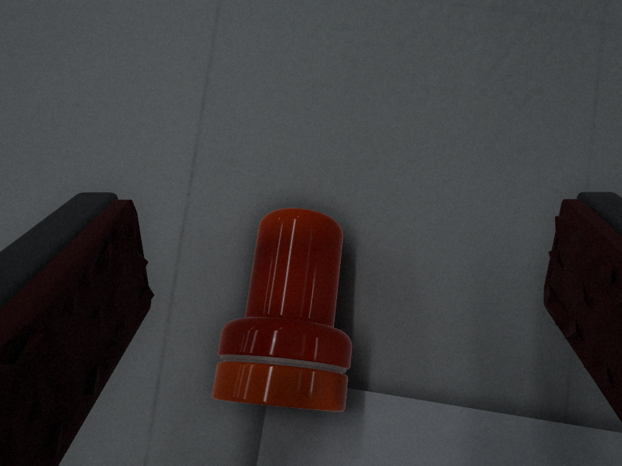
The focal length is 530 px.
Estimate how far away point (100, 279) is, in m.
0.06
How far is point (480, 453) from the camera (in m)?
0.11
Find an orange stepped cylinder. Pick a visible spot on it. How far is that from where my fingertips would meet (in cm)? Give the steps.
Where the fingertips would meet: pixel (349, 252), depth ~ 7.4 cm
Orange stepped cylinder: pixel (297, 249), depth ~ 10.2 cm
Ahead = object depth - fingertip depth = 10.2 - 7.4 = 2.8 cm
Right of the fingertips ~ -1.0 cm
Down from the fingertips ~ 0.0 cm
Total distance = sqrt(ahead**2 + right**2 + down**2) = sqrt(2.8**2 + (-1.0)**2 + 0.0**2) = 3.0 cm
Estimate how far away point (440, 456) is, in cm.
11.3
